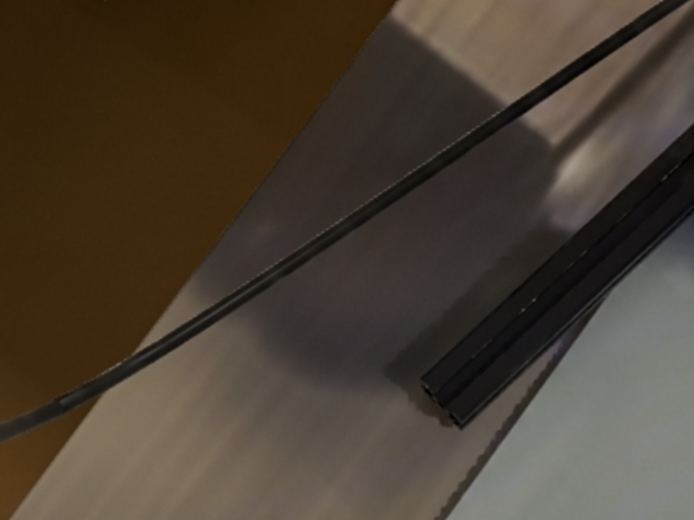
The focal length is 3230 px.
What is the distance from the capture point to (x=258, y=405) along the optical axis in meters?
1.095

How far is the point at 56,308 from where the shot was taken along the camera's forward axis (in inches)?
77.29

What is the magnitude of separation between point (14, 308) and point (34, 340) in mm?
24

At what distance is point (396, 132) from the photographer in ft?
3.659

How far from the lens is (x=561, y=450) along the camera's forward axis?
3.543 feet

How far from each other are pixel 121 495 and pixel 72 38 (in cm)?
94.3

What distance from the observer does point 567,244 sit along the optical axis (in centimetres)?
107.6

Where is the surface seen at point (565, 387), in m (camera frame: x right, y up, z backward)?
(0.073, -0.043, -1.085)

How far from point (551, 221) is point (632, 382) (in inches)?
2.51

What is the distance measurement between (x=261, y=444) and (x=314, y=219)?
0.263 ft

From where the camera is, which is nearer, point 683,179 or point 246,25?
point 683,179

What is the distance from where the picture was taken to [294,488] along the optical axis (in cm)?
108.8

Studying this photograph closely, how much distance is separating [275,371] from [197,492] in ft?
0.160

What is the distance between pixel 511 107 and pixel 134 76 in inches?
39.31

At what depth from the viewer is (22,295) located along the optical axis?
1.966 meters

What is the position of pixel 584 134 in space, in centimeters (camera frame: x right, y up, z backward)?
(8.2, 4.3, -111.2)

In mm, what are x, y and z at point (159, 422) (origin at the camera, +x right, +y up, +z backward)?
(-64, -55, -1095)

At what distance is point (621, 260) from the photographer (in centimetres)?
107.4

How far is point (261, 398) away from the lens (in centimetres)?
109.5

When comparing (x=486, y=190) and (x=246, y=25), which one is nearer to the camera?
(x=486, y=190)

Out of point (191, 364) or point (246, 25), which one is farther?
point (246, 25)
